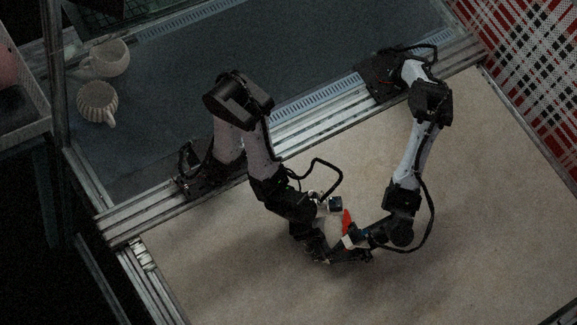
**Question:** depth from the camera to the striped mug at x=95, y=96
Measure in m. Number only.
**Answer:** 2.07

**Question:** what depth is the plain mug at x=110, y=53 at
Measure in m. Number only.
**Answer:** 2.14

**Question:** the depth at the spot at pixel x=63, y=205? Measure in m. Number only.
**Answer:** 2.39

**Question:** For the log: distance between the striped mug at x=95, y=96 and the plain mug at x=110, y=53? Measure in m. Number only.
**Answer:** 0.14

